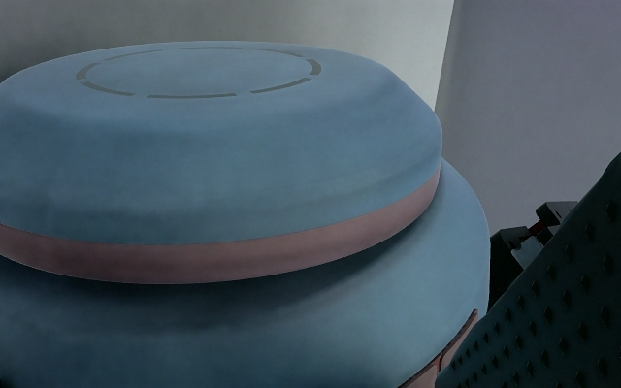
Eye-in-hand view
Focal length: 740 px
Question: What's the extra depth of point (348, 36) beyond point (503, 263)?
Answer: 4.4 inches

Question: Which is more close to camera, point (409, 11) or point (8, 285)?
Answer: Point (8, 285)

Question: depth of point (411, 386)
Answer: 3.3 inches

